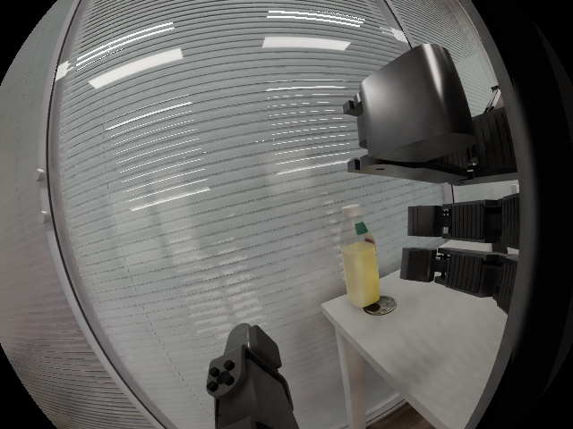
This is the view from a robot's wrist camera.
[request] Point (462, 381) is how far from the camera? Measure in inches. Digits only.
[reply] 5.5
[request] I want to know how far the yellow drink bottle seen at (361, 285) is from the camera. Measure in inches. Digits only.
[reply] 14.7
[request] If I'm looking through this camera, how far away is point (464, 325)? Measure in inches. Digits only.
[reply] 8.9
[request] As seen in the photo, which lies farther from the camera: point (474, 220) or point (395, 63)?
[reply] point (474, 220)
